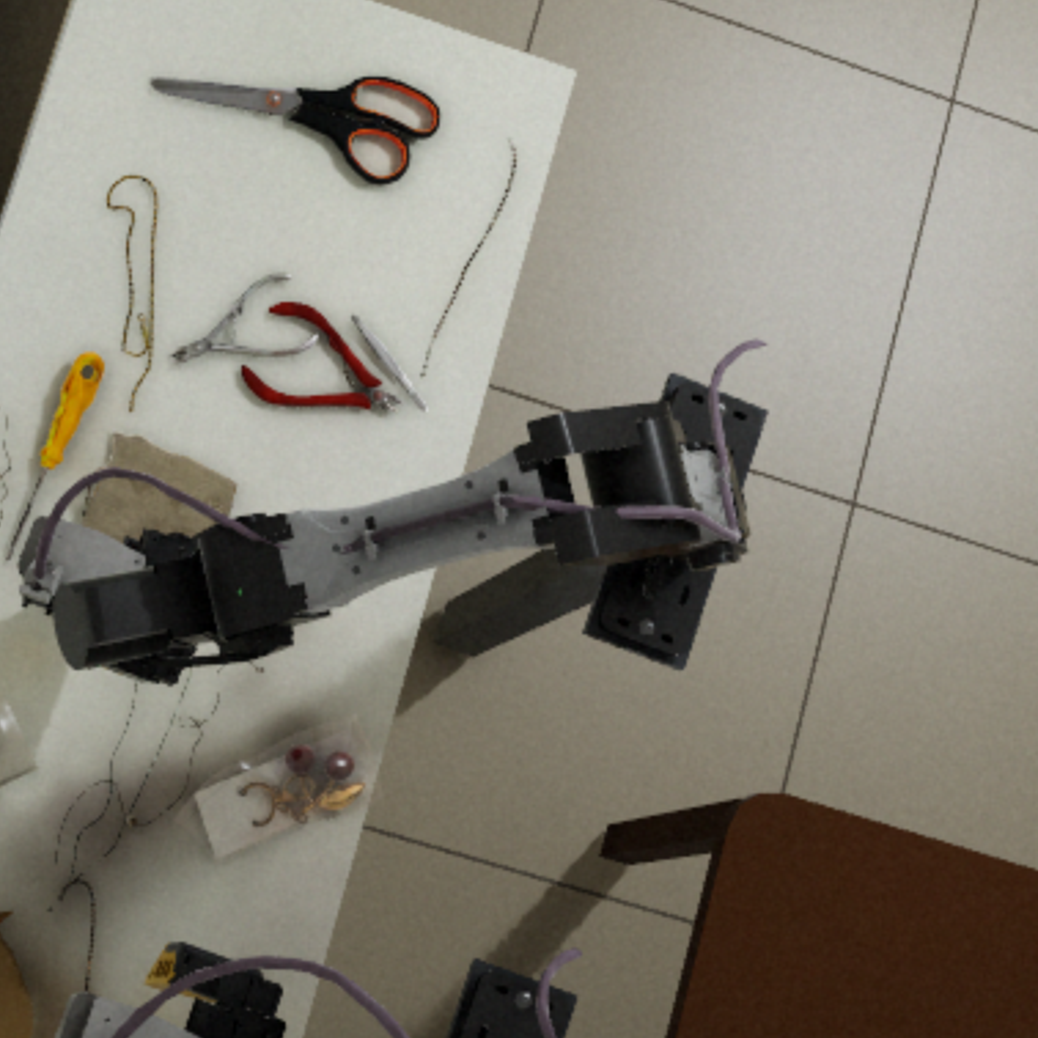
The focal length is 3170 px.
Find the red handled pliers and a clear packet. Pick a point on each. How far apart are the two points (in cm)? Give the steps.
Red handled pliers: pixel (319, 319), depth: about 233.1 cm
Clear packet: pixel (292, 781), depth: about 224.6 cm
Gap across the image: about 32.8 cm
Depth gap = 233.1 - 224.6 = 8.5 cm
Distance = sqrt(gap across the image^2 + depth gap^2) = sqrt(32.8^2 + 8.5^2) = 33.9 cm
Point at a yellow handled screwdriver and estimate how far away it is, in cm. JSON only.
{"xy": [81, 396], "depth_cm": 226.2}
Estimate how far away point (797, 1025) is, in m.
2.624
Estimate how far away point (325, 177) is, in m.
2.363
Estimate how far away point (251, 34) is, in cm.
236.9
